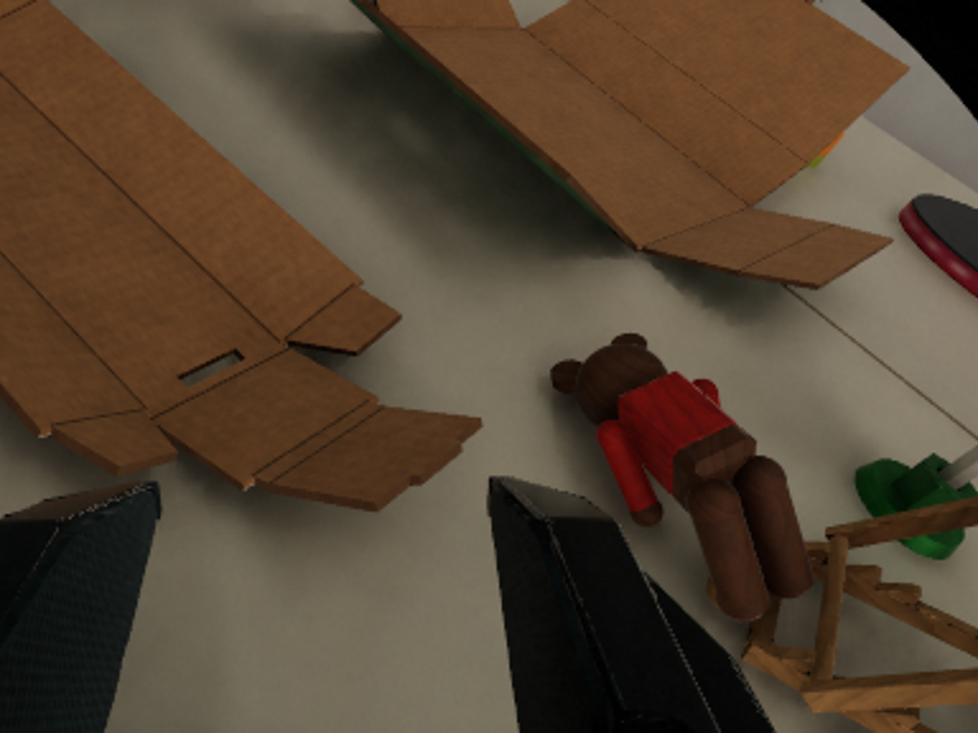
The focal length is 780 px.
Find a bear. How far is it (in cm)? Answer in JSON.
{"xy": [739, 561], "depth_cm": 20.8}
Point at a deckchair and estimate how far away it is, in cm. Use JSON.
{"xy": [867, 701], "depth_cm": 19.0}
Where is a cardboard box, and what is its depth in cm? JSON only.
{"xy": [87, 220], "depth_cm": 23.8}
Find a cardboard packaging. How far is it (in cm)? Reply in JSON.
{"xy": [630, 82], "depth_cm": 48.9}
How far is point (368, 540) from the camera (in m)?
0.199
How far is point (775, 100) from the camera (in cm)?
48.1
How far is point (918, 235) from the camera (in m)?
0.511
